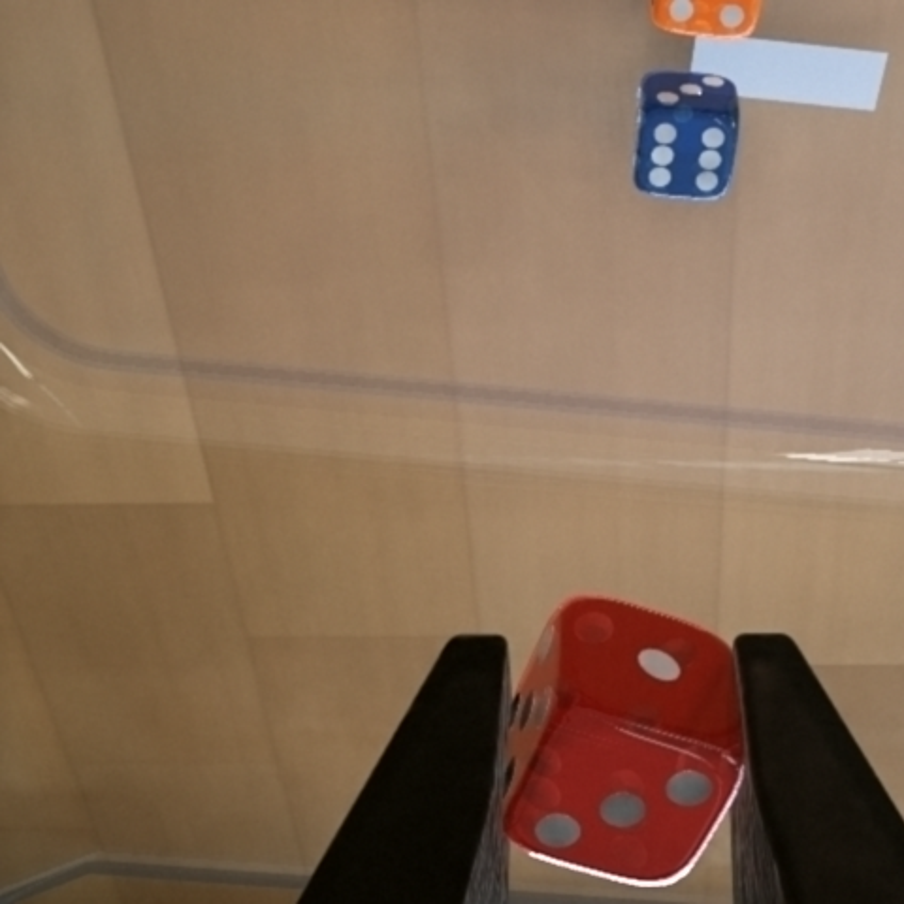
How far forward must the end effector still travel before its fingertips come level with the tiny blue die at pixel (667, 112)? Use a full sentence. The fingertips would come level with the tiny blue die at pixel (667, 112) after a forward move of 10.8 cm.
